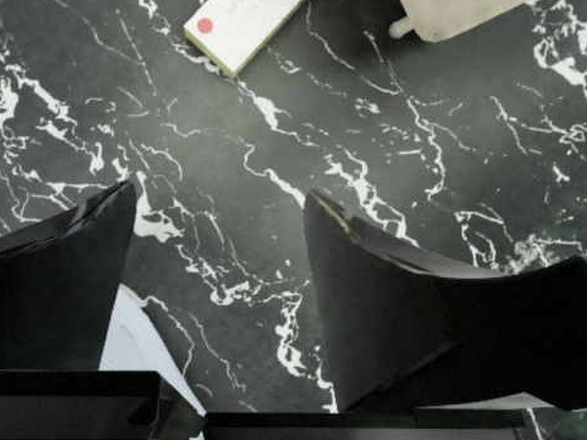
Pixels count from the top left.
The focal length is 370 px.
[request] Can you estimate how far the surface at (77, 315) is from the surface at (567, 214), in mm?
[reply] 370 mm or so.
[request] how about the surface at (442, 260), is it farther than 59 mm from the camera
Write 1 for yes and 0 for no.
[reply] 1
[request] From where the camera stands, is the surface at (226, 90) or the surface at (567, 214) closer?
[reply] The surface at (226, 90) is the nearer one.
